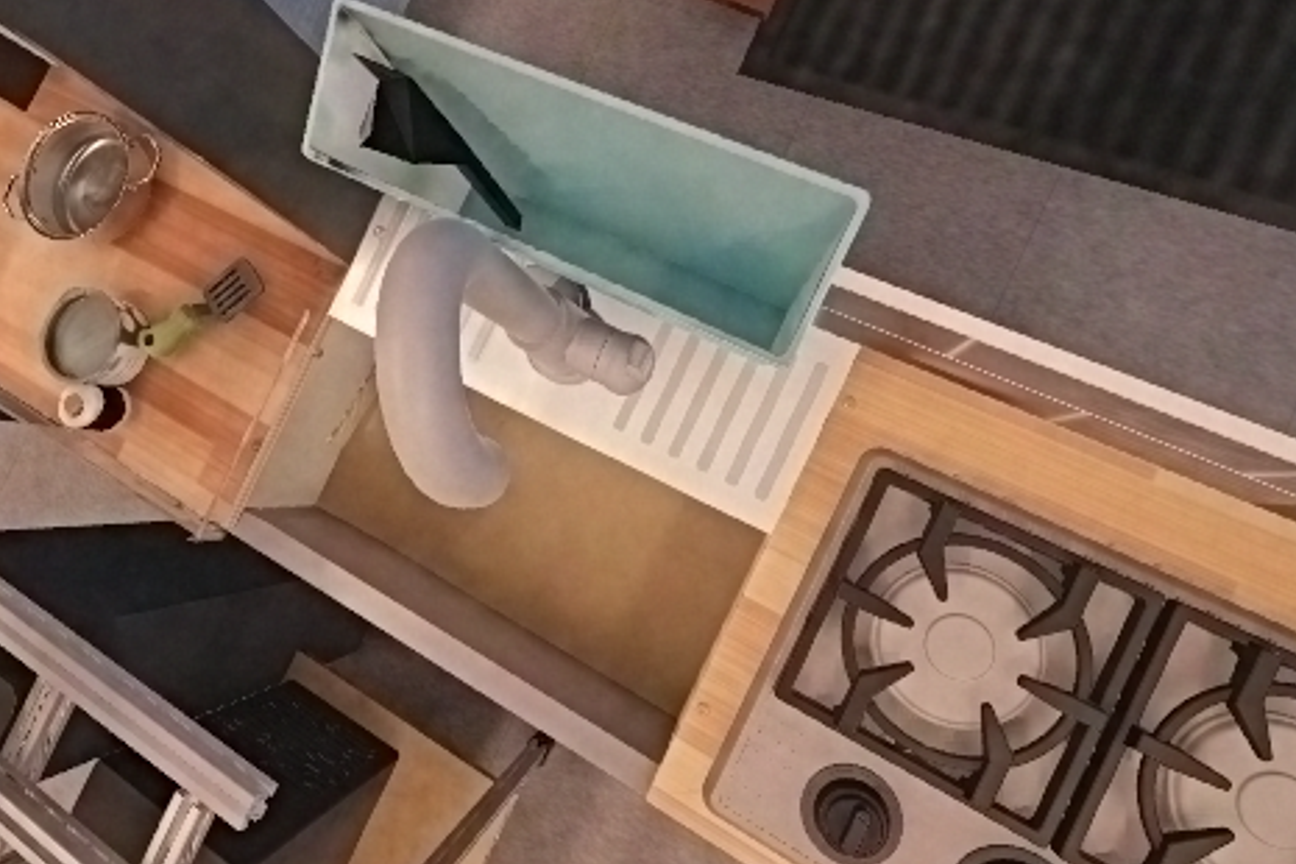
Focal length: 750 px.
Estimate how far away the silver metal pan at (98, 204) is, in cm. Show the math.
True span ≈ 9.6 cm
Edges: (56, 239), (111, 117)
Span in the image = √((111 − 56)² + (239 − 117)²) = 134 px
Distance = focal length × true span ÷ span in the image = 750 × 9.6 ÷ 134 = 53.7 cm
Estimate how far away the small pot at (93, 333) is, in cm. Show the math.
True span ≈ 7.1 cm
Edges: (41, 335), (141, 335)
Span in the image = 141 − 41 = 100 px
Distance = focal length × true span ÷ span in the image = 750 × 7.1 ÷ 100 = 53.2 cm
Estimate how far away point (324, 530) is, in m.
0.545
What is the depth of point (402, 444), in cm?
23.1
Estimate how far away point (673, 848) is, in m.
0.891
